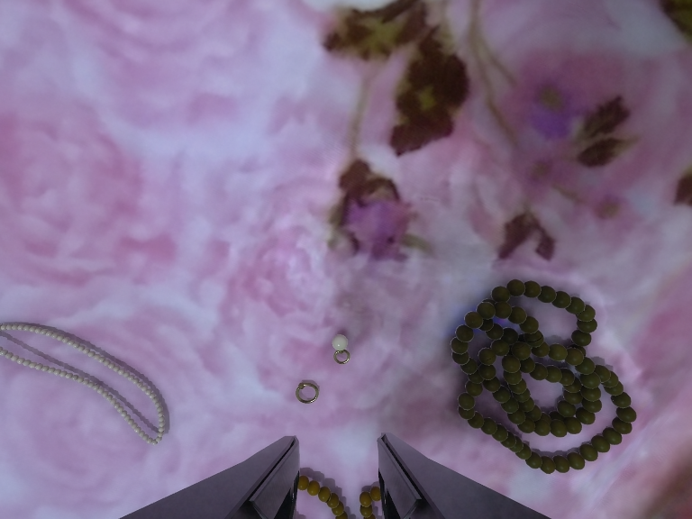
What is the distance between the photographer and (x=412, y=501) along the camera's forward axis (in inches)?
2.55

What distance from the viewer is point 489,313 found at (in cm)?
16.5

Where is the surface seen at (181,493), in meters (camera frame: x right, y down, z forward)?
(-0.031, 0.045, 0.066)

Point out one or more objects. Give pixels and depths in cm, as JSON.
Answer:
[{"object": "dark bead necklace", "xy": [583, 393], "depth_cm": 17.5}, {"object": "brown bead necklace", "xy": [327, 497], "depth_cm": 19.6}, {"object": "white pearl necklace", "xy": [134, 380], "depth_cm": 18.7}]

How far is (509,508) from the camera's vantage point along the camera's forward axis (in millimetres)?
59

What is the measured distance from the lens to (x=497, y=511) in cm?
5.8

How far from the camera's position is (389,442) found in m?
0.10

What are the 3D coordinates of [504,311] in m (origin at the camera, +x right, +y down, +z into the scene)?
(0.075, 0.025, 0.165)

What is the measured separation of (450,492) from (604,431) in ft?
0.59

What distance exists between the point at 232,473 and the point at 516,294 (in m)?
0.14

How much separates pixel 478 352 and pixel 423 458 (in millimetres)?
103

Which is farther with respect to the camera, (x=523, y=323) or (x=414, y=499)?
(x=523, y=323)

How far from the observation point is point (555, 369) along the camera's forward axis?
175 mm

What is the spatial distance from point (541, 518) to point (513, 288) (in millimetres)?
125

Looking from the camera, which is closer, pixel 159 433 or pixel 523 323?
pixel 523 323

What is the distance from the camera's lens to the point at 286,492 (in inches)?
3.43

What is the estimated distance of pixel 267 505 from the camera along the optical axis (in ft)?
0.23

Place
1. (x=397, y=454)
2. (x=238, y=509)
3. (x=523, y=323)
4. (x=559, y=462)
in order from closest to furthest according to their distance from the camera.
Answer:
1. (x=238, y=509)
2. (x=397, y=454)
3. (x=523, y=323)
4. (x=559, y=462)
